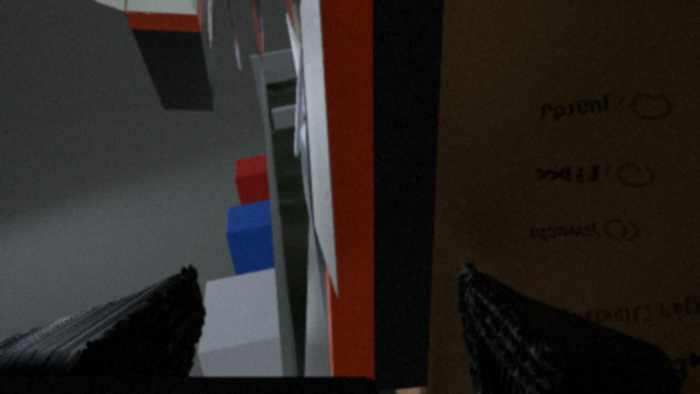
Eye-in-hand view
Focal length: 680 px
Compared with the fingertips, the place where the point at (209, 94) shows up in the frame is higher.
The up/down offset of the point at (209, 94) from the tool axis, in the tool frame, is 1.8in down.
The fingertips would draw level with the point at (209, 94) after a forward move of 13.1in.
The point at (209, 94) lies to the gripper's left.
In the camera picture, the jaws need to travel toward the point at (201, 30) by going up.
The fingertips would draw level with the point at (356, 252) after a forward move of 2.2in.
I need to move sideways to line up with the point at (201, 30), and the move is 3.3in left.
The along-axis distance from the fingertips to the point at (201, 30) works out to 9.9in.
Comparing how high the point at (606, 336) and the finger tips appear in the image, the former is lower.
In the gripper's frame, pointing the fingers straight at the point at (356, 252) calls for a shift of 0.3in right and 0.8in down.
